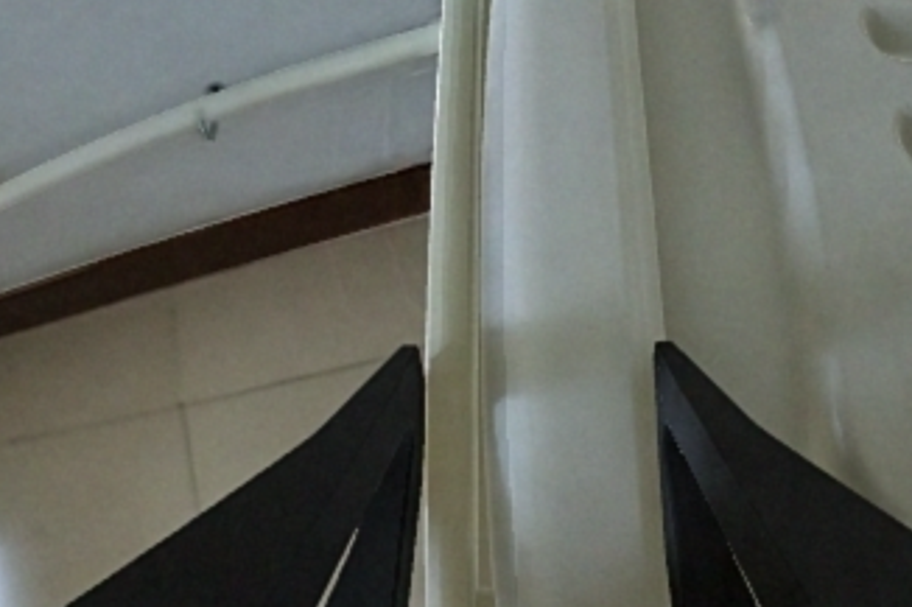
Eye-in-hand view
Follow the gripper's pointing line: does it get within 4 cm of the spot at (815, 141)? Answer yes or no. no
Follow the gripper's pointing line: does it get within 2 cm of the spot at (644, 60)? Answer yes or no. no
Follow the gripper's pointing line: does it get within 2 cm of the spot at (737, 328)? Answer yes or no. no
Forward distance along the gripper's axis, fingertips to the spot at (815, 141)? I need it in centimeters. Still 3.5 cm.
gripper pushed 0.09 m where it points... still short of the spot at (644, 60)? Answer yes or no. no
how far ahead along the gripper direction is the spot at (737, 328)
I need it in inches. Around 0.4 in to go.
